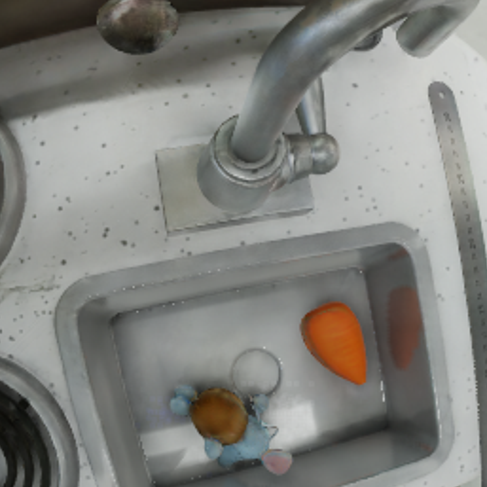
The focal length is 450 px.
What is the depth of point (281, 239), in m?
0.284
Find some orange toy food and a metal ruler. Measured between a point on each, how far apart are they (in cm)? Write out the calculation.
Orange toy food: at (338, 343), depth ~ 34.6 cm
Metal ruler: at (467, 192), depth ~ 32.1 cm
Offset in the image plane ~ 15.1 cm
Depth offset = 34.6 - 32.1 = 2.5 cm
Total distance = sqrt(offset in the image plane**2 + depth offset**2) = sqrt(15.1**2 + 2.5**2) = 15.3 cm
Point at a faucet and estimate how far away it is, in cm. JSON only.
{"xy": [387, 0], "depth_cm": 10.2}
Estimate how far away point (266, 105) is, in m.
0.142
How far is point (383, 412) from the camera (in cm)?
37.6
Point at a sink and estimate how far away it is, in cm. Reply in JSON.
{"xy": [139, 364], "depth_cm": 32.3}
